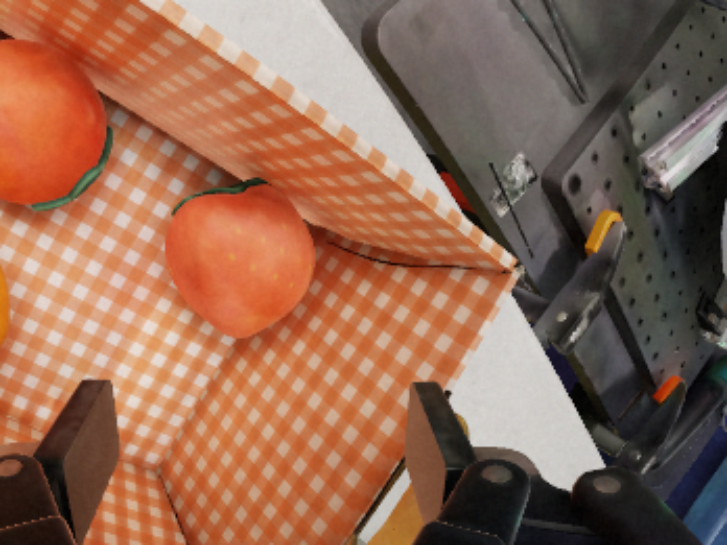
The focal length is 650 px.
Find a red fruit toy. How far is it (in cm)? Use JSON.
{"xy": [226, 247], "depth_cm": 19.7}
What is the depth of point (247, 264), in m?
0.200
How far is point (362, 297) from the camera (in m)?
0.229
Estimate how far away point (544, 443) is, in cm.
37.8
